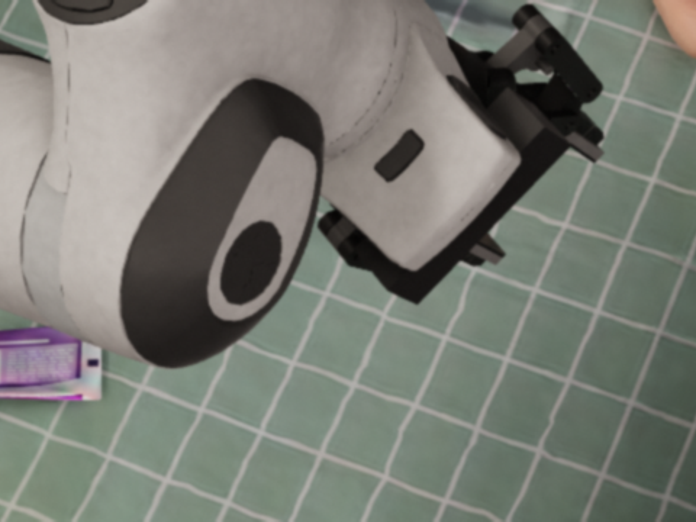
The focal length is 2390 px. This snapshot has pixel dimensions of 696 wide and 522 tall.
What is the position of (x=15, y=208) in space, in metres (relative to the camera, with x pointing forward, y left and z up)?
(0.863, 0.120, 0.019)

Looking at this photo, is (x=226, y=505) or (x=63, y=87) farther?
(x=226, y=505)

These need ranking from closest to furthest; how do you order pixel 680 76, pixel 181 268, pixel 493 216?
pixel 181 268, pixel 493 216, pixel 680 76

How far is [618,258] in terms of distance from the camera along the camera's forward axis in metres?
1.434

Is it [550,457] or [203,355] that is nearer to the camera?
[203,355]

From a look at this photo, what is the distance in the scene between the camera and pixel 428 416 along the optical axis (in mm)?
1401

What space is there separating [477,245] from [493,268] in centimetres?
34.5

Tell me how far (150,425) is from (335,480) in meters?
0.116

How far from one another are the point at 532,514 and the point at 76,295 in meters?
0.570

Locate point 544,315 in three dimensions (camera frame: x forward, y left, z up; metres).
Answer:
(1.423, -0.117, -0.032)

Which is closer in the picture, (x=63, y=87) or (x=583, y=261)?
(x=63, y=87)

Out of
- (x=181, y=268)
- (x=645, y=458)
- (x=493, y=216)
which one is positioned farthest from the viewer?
(x=645, y=458)

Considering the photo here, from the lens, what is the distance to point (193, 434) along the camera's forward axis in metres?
1.406

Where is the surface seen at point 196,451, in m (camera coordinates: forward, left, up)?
(1.401, 0.089, -0.112)

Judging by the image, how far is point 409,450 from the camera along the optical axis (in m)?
1.393

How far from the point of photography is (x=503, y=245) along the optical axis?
1445mm

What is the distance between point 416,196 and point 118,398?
0.538 m

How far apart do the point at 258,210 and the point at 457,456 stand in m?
0.559

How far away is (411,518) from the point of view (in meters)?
1.373

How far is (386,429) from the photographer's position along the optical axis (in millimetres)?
1399

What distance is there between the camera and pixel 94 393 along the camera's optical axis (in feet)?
4.656

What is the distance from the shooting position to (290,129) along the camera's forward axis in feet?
2.812

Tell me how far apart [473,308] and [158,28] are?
63.5 centimetres
